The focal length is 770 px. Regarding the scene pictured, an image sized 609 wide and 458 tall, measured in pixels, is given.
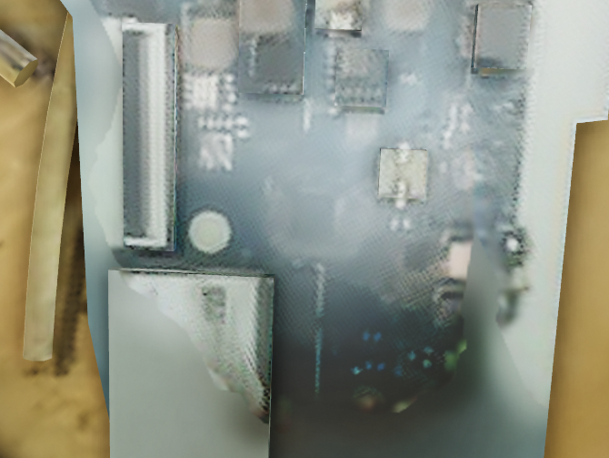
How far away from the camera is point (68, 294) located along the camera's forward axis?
0.116 meters

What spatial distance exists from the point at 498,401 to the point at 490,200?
30mm

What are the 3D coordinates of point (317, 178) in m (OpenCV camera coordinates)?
(0.002, -0.007, 0.108)

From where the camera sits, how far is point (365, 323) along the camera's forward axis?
11.2 cm

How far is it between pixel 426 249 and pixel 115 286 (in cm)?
4.5

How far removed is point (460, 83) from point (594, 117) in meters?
0.019

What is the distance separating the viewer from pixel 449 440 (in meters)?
0.115

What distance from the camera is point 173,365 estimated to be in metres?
0.112

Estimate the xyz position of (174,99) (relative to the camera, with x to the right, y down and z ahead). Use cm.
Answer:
(-1.8, -1.8, 10.5)

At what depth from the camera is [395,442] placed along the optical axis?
0.115 meters

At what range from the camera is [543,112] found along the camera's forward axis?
105 mm

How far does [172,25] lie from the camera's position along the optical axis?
0.337 ft

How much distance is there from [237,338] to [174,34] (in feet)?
0.142

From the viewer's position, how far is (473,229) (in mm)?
108

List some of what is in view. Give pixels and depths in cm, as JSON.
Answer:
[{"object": "tan strip", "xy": [63, 119], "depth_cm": 10.9}]
